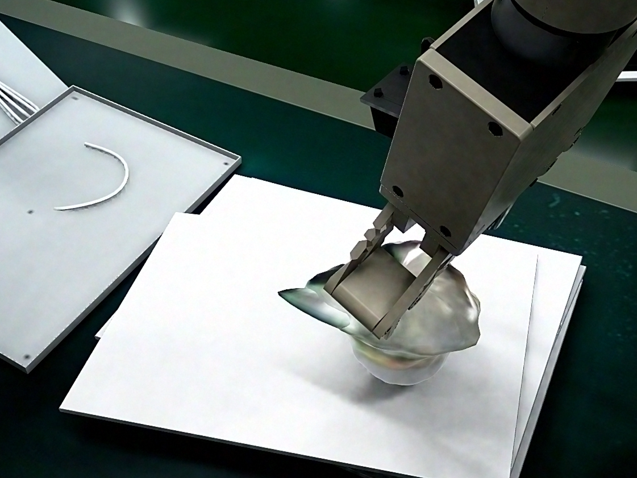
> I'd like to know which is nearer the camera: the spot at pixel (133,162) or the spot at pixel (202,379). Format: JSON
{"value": "spot at pixel (202,379)"}
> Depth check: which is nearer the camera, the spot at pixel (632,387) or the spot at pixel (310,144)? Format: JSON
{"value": "spot at pixel (632,387)"}
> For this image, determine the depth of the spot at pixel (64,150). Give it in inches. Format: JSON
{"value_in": 27.4}
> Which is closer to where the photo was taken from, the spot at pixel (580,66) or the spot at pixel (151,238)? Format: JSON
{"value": "spot at pixel (580,66)"}
